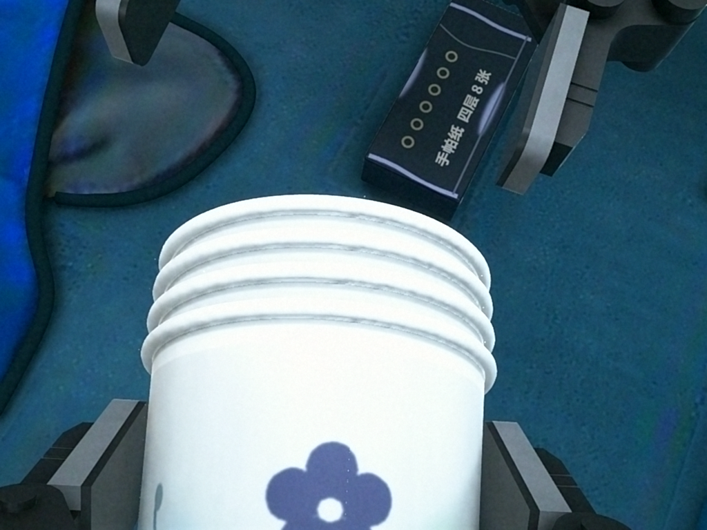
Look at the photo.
Which way must you shift to be aligned with the small black box seen at <422, 161>: left or right?
Answer: Looks like right.
What is the depth gap between the gripper fingertips and the small black box seen at <422, 161>, along the approach direction only?
Answer: 22.0 cm forward.
Distance between end-effector fingertips and the surface at <95, 39>?
Answer: Estimated at 31.5 cm.
how much sideways and how much vertical for the gripper to target the surface at <104, 184>
Answer: 10.8 cm left and 3.3 cm up to line up with the surface at <104, 184>.
Determine the lateral and vertical displacement of the end effector required to align it with the surface at <85, 153> in the tool frame.
Answer: Move 11.9 cm left and 4.8 cm up to align with the surface at <85, 153>.
What is the depth gap between the gripper fingertips and the surface at <85, 153>, along the approach direction only?
Answer: Around 23.7 cm to go.
